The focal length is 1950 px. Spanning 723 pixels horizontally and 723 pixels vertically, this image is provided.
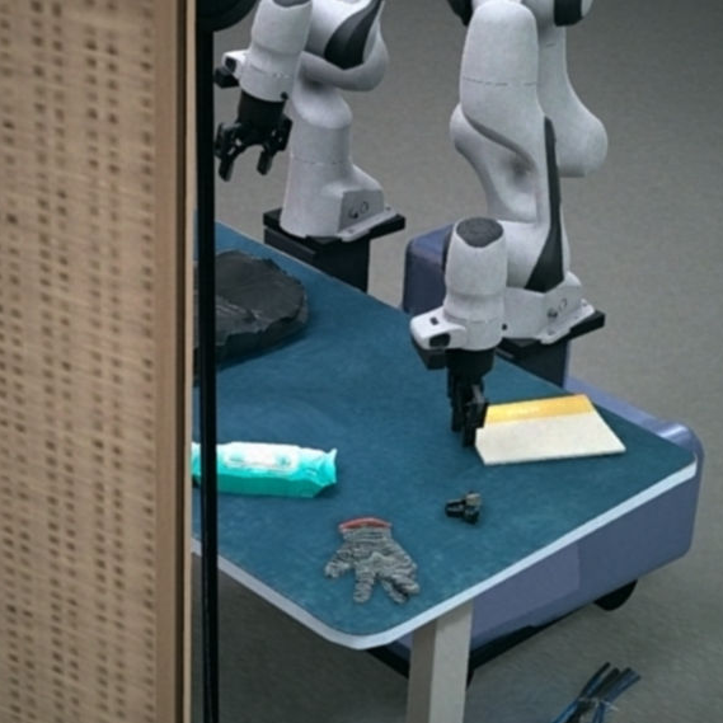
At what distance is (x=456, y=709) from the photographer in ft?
9.79

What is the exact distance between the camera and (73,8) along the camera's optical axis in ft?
5.91

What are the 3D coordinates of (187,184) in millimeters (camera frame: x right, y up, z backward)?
(-162, 164, -1811)

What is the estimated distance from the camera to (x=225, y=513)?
273.3cm

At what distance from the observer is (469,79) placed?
2.79m

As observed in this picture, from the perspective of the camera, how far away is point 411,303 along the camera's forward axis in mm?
3560

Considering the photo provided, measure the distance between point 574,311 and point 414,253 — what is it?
0.36 meters

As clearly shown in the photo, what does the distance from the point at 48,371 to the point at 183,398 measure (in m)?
0.17

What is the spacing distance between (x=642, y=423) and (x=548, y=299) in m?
0.62

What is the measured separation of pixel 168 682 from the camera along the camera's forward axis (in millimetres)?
2079

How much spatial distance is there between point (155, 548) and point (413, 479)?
0.86 meters

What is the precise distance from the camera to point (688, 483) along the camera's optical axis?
12.160ft

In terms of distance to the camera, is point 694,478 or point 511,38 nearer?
point 511,38

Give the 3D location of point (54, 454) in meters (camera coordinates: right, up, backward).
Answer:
(-0.322, -0.097, -2.046)

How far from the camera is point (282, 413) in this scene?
299.3 cm

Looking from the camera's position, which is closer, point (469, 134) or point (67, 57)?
point (67, 57)

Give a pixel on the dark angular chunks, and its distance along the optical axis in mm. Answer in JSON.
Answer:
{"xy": [466, 508], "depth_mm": 2744}

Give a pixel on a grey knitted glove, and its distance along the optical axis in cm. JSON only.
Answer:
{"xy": [380, 554], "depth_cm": 263.6}

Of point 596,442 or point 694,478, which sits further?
point 694,478
